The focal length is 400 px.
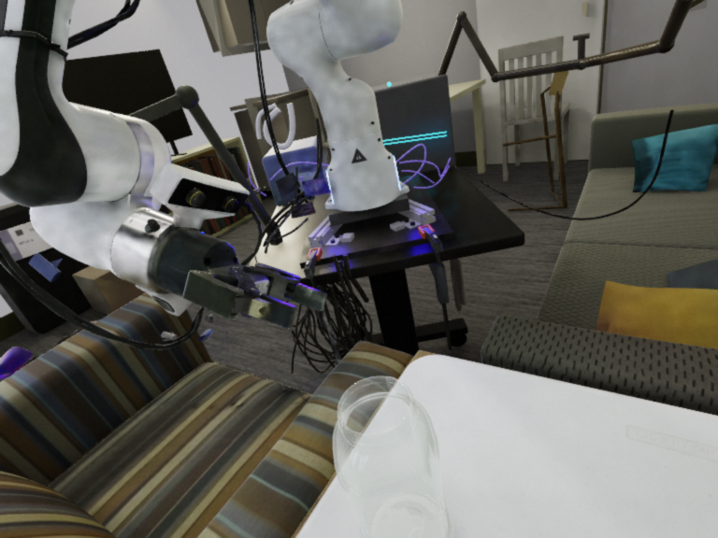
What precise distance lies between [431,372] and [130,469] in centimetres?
68.7

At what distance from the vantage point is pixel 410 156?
3.792ft

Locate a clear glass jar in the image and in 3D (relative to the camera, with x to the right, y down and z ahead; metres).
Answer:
[366, 450], at (0.006, 0.126, 0.275)

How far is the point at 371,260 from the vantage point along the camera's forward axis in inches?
29.56

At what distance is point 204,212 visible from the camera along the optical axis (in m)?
0.445

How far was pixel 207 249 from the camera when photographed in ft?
1.344

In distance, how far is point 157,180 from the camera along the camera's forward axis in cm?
38.1

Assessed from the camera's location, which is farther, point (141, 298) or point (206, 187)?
point (141, 298)

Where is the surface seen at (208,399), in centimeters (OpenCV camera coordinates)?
(-36.4, 31.7, 96.0)

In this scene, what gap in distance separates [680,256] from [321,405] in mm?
1024

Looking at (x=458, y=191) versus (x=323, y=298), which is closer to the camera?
(x=323, y=298)

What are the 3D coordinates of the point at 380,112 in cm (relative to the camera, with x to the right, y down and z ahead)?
(5.8, -43.5, 109.8)

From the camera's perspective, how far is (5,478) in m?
0.686

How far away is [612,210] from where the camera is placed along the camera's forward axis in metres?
1.348

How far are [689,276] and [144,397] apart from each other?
1.332 metres

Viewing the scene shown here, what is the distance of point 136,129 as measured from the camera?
0.423 meters

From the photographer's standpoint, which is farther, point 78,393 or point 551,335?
point 78,393

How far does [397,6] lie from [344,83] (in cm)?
15.1
